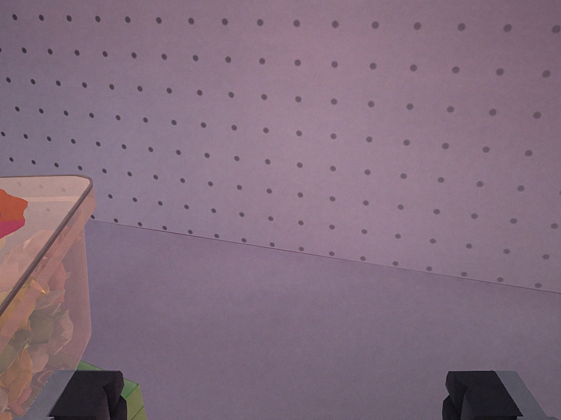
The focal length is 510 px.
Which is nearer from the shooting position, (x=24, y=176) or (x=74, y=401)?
(x=74, y=401)

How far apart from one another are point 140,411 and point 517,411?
0.384 ft

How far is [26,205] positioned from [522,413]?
138 mm

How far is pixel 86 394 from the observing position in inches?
4.28

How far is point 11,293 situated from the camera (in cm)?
11.3

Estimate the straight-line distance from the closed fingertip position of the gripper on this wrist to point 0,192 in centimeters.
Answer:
10.6

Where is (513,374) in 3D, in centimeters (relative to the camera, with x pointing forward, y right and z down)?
(11.4, 5.2, 3.7)

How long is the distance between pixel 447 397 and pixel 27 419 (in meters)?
0.09

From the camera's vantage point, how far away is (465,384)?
11.2cm

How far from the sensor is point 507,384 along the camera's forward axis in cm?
11.1

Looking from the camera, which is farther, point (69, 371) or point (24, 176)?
point (24, 176)

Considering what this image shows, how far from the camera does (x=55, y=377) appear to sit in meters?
0.11

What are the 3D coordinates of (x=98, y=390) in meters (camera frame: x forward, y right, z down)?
(0.110, -0.039, 0.039)

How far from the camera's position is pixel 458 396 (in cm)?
11.3

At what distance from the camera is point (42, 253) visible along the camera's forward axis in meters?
0.13

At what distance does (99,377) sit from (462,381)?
0.263ft

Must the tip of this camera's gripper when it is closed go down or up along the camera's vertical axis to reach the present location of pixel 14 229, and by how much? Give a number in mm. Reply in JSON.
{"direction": "up", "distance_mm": 38}

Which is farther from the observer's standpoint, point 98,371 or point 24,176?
point 24,176

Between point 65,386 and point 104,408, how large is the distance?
1.1 cm

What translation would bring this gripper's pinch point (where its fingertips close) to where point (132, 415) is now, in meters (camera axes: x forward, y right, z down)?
(0.042, -0.049, 0.023)

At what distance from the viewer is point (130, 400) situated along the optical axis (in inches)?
6.39

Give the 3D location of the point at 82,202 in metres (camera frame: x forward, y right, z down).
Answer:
(0.155, -0.060, -0.002)

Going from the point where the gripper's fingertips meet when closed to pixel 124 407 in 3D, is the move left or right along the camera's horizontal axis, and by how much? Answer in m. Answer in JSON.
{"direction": "left", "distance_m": 0.038}

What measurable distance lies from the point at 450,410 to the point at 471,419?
1.5 centimetres

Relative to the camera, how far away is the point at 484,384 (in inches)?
4.39
